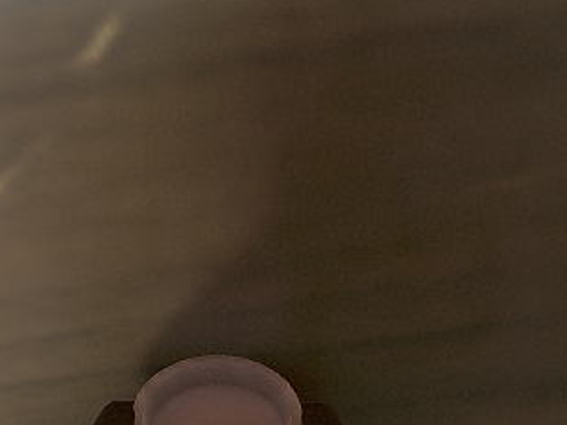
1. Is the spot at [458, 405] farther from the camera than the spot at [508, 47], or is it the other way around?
spot at [458, 405]
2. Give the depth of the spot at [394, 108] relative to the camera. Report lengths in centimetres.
9.3
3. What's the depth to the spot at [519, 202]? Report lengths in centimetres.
10.0
